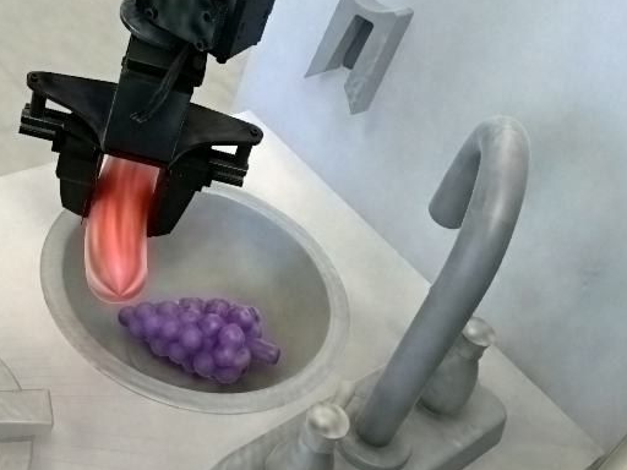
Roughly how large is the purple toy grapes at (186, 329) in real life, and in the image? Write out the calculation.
Actual size ≈ 9.0 cm
Edges: (120, 310), (280, 357)
Apparent size = √((280 − 120)² + (357 − 310)²) = 167 px
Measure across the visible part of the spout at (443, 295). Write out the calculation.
Actual size ≈ 14.2 cm
Edges: (398, 430), (505, 116)
Apparent size = √((505 − 398)² + (430 − 116)²) = 332 px
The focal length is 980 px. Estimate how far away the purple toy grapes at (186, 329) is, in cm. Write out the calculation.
Distance = focal length × actual size ÷ apparent size = 980 × 9.0 ÷ 167 = 52.8 cm
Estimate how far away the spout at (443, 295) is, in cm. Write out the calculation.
Distance = focal length × actual size ÷ apparent size = 980 × 14.2 ÷ 332 = 41.9 cm
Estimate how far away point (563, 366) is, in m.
0.504
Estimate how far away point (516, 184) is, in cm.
37.0
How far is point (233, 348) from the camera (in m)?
0.502
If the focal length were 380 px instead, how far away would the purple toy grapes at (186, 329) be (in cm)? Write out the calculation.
Distance = focal length × actual size ÷ apparent size = 380 × 9.0 ÷ 167 = 20.5 cm
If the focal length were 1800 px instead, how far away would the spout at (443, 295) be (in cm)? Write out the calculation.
Distance = focal length × actual size ÷ apparent size = 1800 × 14.2 ÷ 332 = 77.0 cm
